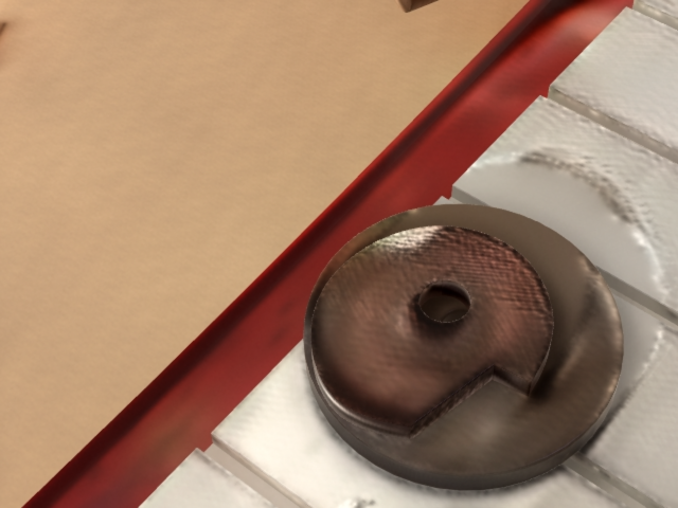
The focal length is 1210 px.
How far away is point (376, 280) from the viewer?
537mm

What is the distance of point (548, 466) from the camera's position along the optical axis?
1.646ft

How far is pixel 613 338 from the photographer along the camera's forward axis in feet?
1.740

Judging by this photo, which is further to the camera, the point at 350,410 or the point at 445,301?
the point at 445,301

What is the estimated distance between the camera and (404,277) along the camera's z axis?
0.537m

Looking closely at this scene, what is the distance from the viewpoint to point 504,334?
20.39 inches

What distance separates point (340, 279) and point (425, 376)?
0.062 metres

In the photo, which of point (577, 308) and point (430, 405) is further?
point (577, 308)

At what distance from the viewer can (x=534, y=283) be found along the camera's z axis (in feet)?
1.753

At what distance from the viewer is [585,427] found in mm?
504

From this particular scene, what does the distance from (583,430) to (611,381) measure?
1.10 inches

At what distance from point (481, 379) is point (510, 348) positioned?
0.018 meters

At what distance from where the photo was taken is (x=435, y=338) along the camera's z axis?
51.7 centimetres

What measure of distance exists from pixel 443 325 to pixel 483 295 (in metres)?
0.024

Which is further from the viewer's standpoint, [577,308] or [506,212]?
[506,212]

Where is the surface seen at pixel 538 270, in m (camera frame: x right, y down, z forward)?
(0.091, 0.007, 0.554)

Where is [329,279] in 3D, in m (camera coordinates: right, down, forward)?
(-0.004, 0.012, 0.537)
